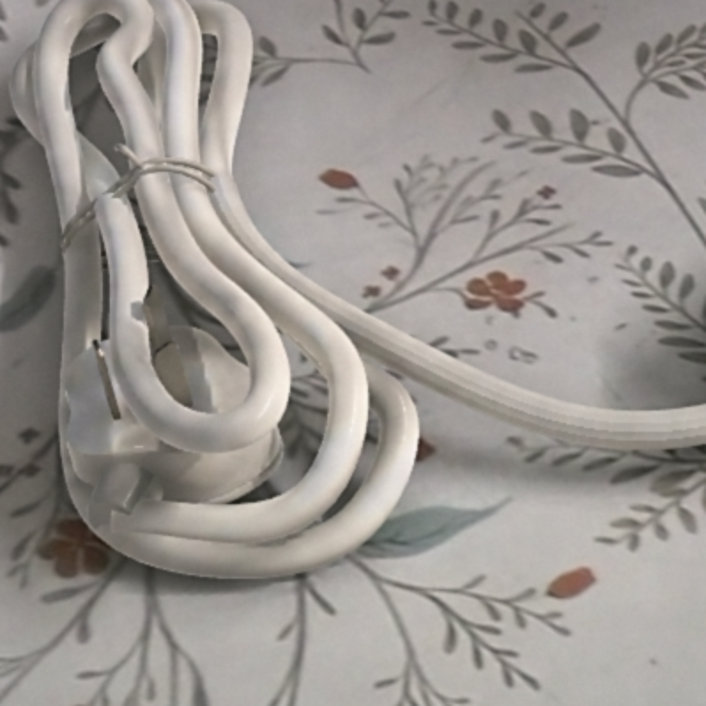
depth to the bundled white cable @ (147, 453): 31.5 inches
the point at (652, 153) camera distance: 34.8 inches
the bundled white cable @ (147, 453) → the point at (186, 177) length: 2.9 inches
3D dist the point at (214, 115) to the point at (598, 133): 3.3 inches
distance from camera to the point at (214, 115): 34.3 inches
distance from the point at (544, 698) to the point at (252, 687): 2.2 inches
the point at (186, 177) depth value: 33.4 inches
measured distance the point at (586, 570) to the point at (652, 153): 4.9 inches
